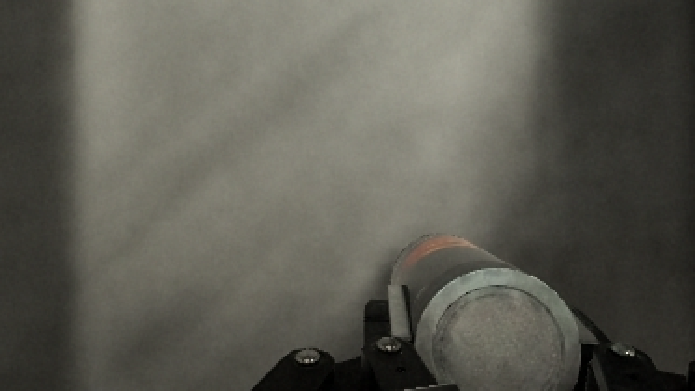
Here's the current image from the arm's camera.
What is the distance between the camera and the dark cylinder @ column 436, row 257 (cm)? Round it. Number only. 16
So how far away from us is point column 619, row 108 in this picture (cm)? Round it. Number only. 24
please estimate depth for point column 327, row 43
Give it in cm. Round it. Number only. 24
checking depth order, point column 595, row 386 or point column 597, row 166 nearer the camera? point column 595, row 386
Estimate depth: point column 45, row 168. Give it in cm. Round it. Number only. 24
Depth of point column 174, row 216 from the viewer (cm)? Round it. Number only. 24
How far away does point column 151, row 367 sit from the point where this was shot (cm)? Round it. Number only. 24
